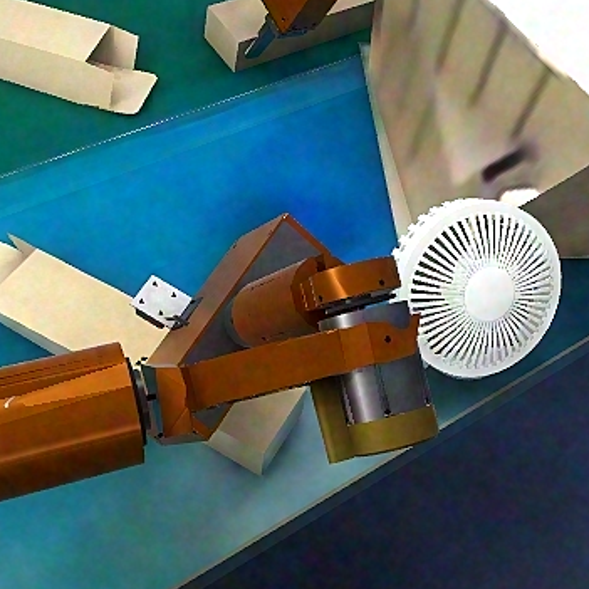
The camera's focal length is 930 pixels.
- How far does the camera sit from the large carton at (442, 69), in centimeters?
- 85.2 cm.
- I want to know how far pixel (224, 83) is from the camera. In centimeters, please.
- 101.1 cm.
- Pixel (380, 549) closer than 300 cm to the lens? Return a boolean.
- True
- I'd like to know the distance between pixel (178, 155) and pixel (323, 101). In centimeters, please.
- 17.6 cm.
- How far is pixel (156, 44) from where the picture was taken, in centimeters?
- 103.6 cm.
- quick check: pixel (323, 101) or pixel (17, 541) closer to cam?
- Pixel (17, 541).
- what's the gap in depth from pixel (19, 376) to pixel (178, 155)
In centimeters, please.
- 50.5 cm.
